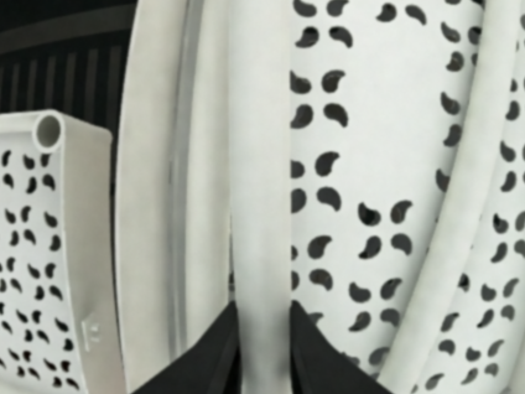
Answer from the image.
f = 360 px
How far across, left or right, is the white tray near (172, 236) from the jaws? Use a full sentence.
The lateral move that lines the hand up with the white tray near (172, 236) is 1.4 inches to the left.

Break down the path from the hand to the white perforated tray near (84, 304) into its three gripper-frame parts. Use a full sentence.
The arm brings its fingertips to the white perforated tray near (84, 304) by translating the gripper 3.6 inches to the left, 1.1 inches down and 1.3 inches forward.

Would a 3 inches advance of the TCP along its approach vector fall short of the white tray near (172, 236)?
No

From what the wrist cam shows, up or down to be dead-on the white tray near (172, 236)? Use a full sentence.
In the wrist camera frame, the gripper points at the white tray near (172, 236) by going up.

